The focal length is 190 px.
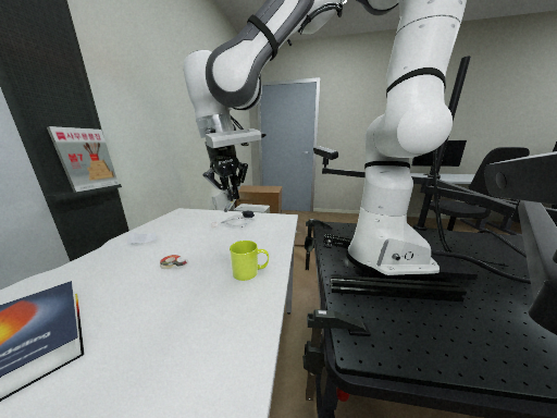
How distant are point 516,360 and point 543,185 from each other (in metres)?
0.407

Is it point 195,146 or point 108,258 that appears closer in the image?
point 108,258

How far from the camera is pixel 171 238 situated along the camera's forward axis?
825 mm

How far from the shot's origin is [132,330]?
0.414m

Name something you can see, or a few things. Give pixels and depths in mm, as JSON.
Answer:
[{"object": "catalogue", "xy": [88, 144], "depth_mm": 941}, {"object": "green mug", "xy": [245, 249], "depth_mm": 624}, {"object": "clear plastic bag", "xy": [244, 221], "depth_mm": 987}, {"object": "folded paper", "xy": [145, 238], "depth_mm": 799}]

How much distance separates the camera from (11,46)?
71.6cm

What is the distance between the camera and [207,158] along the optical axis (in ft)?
6.733

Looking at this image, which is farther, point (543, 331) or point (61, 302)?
point (61, 302)

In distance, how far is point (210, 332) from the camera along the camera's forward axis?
0.410 metres

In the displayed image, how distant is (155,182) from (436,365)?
1674 mm

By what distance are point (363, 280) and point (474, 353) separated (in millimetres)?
202

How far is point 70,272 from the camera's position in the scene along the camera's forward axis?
1.969ft

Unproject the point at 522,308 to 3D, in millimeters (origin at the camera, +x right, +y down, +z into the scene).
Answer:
(548, 223, 421)

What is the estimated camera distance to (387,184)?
445 mm

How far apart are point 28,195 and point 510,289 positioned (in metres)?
1.684

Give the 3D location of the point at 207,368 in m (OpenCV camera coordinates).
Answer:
(-0.131, 0.292, 0.344)

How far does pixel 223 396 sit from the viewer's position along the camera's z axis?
305 millimetres
